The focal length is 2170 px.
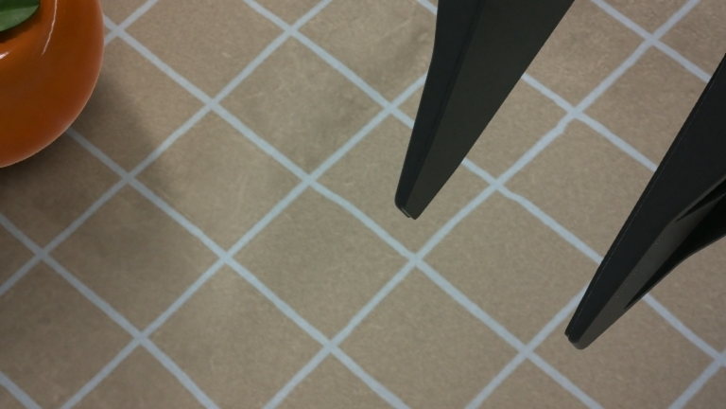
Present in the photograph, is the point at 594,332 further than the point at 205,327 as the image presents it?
No

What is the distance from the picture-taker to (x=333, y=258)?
699 mm

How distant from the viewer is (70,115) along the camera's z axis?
2.319ft

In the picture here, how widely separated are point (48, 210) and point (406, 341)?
5.13 inches

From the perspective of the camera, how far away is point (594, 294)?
16.52 inches

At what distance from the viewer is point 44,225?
2.348 feet

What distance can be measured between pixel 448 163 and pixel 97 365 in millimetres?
267

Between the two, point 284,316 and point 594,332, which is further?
point 284,316

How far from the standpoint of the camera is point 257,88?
736 millimetres

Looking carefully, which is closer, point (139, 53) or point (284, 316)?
point (284, 316)

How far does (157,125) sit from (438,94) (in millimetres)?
320

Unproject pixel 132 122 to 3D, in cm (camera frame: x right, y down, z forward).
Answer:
(-7.8, -2.8, 73.4)

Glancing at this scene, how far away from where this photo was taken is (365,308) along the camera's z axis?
68.9 cm

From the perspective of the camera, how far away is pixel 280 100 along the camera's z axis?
0.73 m

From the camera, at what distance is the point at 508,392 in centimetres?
66.9

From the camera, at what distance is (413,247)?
2.294 ft

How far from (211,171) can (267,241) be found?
35 mm

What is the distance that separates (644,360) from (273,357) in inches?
4.56

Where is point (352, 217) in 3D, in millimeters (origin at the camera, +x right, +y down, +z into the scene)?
(-4, 4, 707)

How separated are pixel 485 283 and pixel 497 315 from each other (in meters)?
0.01

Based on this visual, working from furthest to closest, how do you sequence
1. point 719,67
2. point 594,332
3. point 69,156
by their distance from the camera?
point 69,156 > point 594,332 > point 719,67

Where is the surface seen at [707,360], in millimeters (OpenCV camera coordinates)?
(106, 48, 669)

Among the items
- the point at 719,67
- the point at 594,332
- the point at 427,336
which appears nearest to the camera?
the point at 719,67
